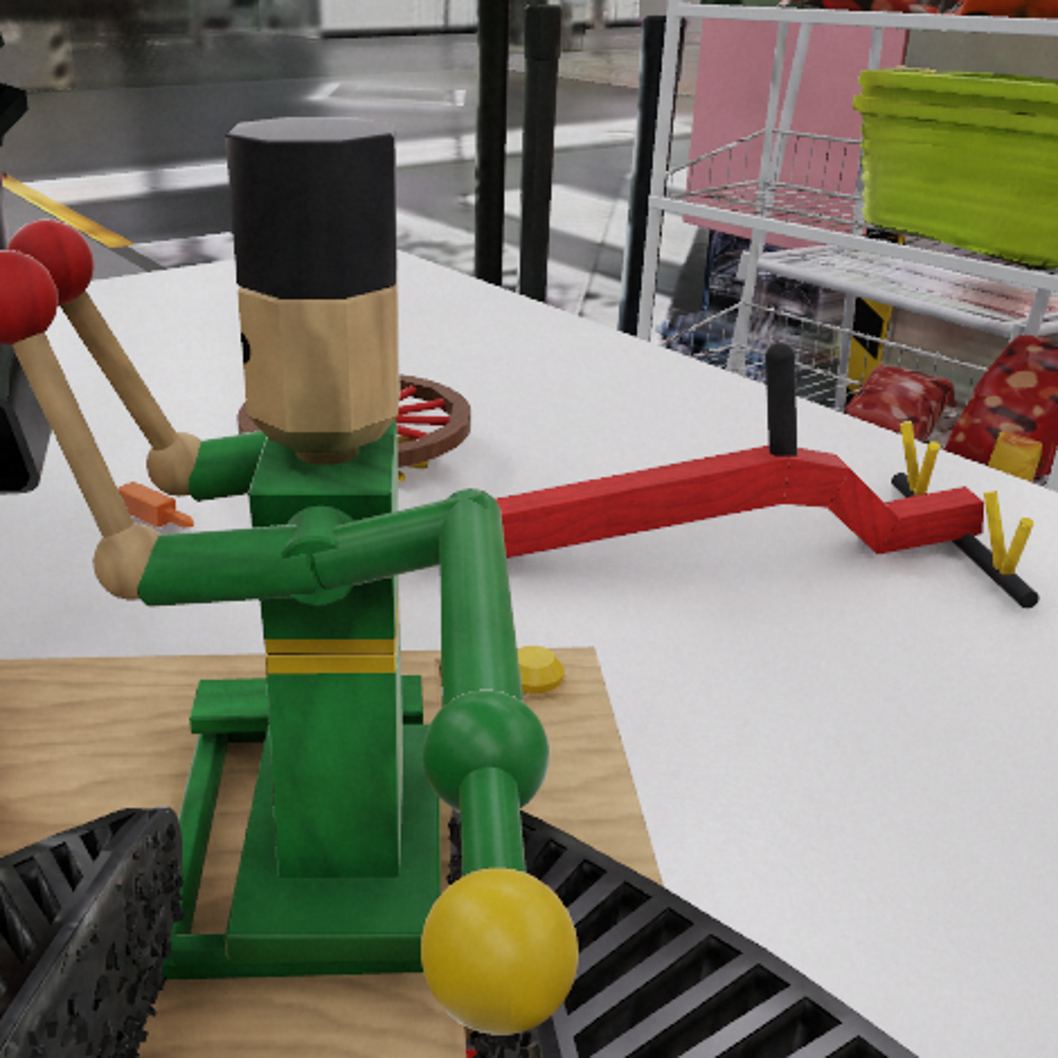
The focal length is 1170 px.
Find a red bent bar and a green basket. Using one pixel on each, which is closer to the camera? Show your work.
Red bent bar: at (579, 516), depth ~ 41.7 cm
Green basket: at (962, 145), depth ~ 145.2 cm
Compare the depths: 41.7 < 145.2
Closer: red bent bar
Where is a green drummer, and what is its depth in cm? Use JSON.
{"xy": [309, 273], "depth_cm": 9.8}
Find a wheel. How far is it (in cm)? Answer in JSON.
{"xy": [455, 428], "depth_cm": 48.2}
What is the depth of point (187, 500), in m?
0.481
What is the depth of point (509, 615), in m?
0.086
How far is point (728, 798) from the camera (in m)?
0.314
